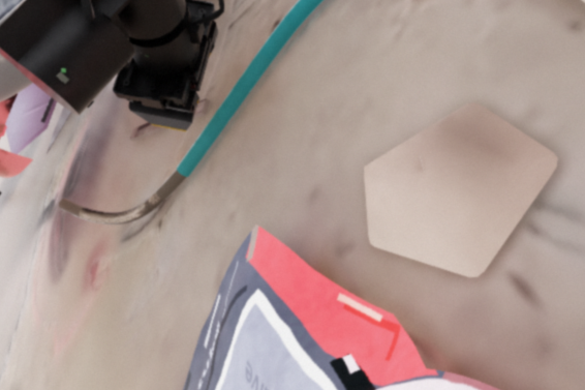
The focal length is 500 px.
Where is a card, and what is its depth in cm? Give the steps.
Position in the image: (470, 159)
Edges: (399, 255), (496, 115)
Size in pixels = sqrt((496 - 399)^2 + (255 - 115)^2) = 170 px
Real size ≈ 8.8 cm
Depth = focal length * real size / size in pixels = 500 * 8.8 / 170 = 25.9 cm
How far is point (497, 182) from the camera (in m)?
0.237
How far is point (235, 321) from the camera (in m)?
0.303
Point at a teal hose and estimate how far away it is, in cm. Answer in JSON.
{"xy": [206, 141], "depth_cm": 49.9}
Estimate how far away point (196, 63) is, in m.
0.436
